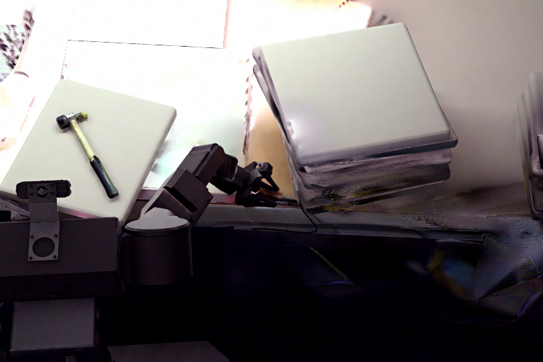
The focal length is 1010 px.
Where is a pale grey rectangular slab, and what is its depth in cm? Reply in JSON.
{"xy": [372, 74], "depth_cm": 238.3}
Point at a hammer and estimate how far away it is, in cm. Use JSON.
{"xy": [103, 174], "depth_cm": 251.1}
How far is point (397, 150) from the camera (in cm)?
232.3
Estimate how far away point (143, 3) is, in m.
2.840
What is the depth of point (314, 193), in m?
2.363
